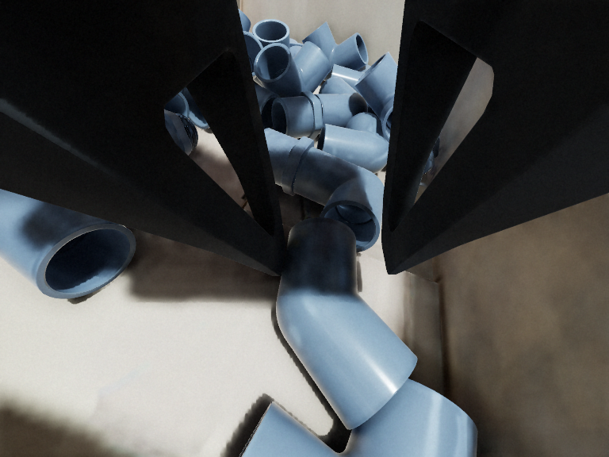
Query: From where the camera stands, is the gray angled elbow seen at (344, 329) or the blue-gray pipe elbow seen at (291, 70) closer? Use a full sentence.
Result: Checking the gray angled elbow seen at (344, 329) against the blue-gray pipe elbow seen at (291, 70), the one with less depth is the gray angled elbow.
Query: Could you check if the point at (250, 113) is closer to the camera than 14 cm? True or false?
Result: true
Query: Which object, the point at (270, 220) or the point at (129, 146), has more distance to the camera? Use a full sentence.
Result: Between the point at (129, 146) and the point at (270, 220), the one that lies farther from the camera is the point at (270, 220).
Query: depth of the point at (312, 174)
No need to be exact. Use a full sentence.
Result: The camera is separated from the point at (312, 174) by 12 cm.
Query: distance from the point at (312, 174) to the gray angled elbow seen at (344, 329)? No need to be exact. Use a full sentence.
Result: The Euclidean distance from the point at (312, 174) to the gray angled elbow seen at (344, 329) measures 8 cm.
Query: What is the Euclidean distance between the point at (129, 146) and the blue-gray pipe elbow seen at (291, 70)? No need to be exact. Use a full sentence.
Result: The point at (129, 146) and the blue-gray pipe elbow seen at (291, 70) are 15 cm apart.
